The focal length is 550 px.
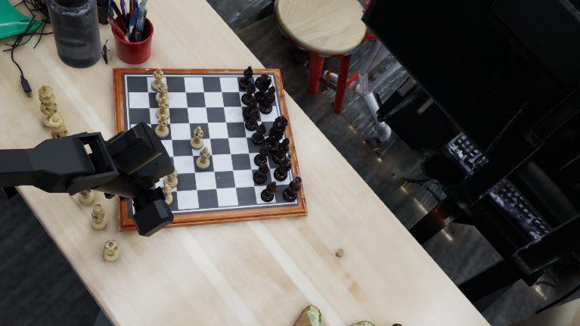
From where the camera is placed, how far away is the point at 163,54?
1.283m

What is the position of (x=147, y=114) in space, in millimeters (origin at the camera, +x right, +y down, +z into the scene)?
(-302, -102, 1178)

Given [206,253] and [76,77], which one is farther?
[76,77]

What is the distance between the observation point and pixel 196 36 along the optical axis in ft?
4.356

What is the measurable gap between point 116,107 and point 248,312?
0.504m

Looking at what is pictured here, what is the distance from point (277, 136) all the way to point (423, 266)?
42.4 centimetres

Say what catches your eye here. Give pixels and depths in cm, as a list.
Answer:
- tall light chess king (44,95): 105.0 cm
- red cup (132,50): 120.2 cm
- dark water bottle (80,54): 116.6 cm

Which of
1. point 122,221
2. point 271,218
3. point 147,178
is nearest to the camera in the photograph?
point 147,178

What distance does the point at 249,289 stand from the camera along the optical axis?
1075 millimetres

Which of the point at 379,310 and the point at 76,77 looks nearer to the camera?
the point at 379,310

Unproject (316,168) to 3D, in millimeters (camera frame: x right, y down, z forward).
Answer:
(60, 12, 1235)

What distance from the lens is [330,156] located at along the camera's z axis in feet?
4.127

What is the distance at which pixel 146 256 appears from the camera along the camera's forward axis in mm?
1060

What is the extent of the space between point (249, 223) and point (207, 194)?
0.340 feet

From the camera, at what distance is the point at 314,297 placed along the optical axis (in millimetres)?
1096

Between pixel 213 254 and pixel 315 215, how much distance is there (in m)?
0.235

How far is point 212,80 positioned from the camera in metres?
1.256

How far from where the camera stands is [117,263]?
1.042 m
